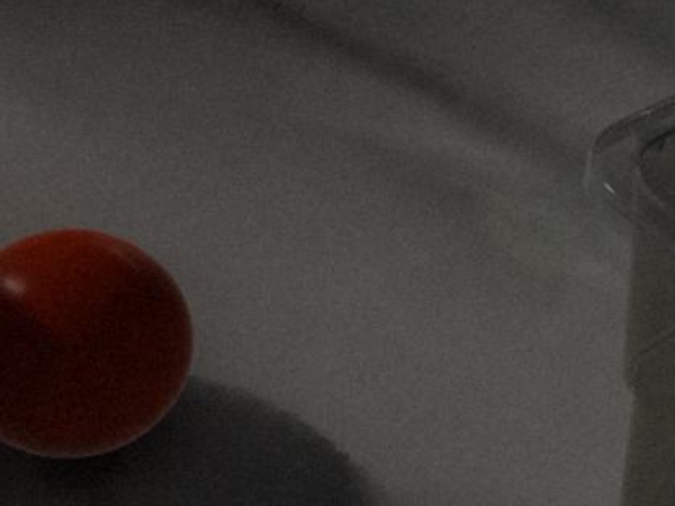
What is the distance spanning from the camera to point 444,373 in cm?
40.4

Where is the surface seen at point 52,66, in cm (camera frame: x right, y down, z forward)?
(-8.3, -5.5, 48.5)

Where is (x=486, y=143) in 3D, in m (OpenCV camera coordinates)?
(0.044, -0.032, 0.478)

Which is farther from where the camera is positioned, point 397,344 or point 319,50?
point 319,50

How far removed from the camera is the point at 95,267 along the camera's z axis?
34.8cm

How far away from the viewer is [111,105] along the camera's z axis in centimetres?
47.4

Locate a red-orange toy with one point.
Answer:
(100,318)

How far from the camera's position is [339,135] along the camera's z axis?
47.4 centimetres

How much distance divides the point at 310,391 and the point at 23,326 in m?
0.08

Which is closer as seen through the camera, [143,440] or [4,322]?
[4,322]

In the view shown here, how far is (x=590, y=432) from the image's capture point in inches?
15.47

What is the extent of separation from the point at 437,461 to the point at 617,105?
16.4cm

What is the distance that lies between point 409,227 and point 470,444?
0.08m

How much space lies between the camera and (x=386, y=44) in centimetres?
51.3

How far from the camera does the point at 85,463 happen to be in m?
0.37

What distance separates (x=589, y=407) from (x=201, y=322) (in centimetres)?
9.8

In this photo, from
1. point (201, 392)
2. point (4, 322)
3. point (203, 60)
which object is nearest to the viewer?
point (4, 322)

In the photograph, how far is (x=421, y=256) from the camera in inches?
17.19
